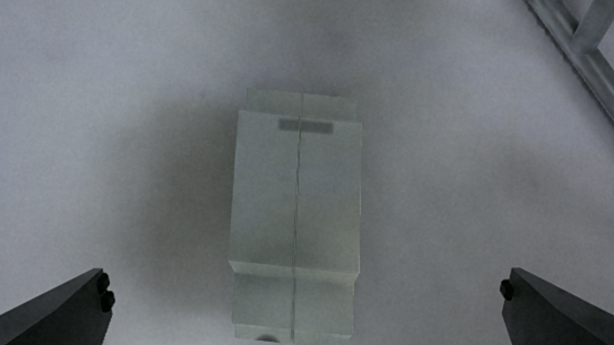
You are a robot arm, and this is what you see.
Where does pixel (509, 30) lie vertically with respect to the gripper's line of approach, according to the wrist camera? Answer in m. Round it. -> up: 0.04
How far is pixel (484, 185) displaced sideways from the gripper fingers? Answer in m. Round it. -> right: 0.06
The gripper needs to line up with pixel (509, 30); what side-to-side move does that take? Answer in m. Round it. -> right: 0.08
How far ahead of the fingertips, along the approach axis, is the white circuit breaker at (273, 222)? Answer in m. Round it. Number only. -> 0.03
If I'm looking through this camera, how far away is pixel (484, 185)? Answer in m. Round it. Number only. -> 0.17
